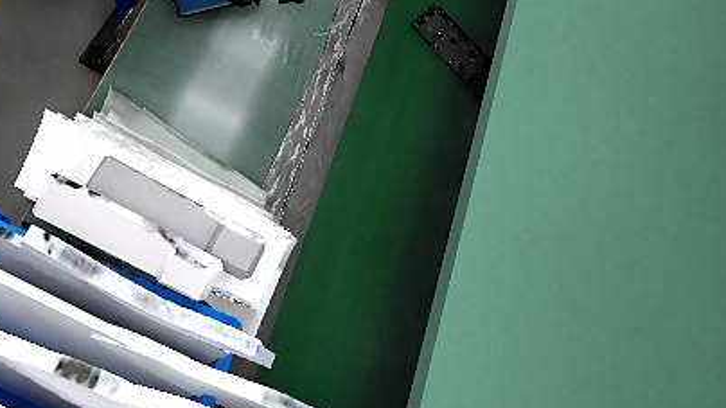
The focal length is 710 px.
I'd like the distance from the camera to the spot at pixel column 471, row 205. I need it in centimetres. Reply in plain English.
Maybe 54.6 cm.
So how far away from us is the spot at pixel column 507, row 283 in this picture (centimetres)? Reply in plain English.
About 53.5 cm.
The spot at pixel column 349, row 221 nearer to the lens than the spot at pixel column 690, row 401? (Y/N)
N
